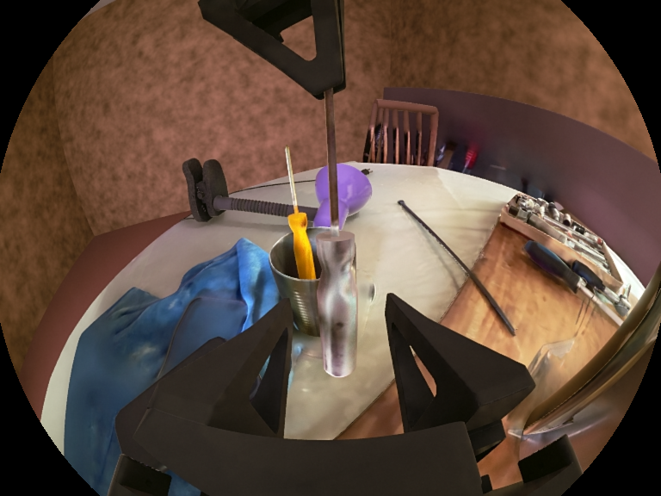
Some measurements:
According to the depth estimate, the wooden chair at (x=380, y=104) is 74.2cm from the camera.
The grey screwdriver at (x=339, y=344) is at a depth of 11.5cm.
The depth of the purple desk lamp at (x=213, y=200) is 39.1cm.
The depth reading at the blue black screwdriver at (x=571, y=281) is 21.7cm.
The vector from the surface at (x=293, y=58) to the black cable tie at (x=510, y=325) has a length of 28.5cm.
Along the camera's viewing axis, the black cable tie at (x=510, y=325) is 18.6cm out.
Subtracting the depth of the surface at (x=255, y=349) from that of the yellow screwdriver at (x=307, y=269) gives 17.6cm.
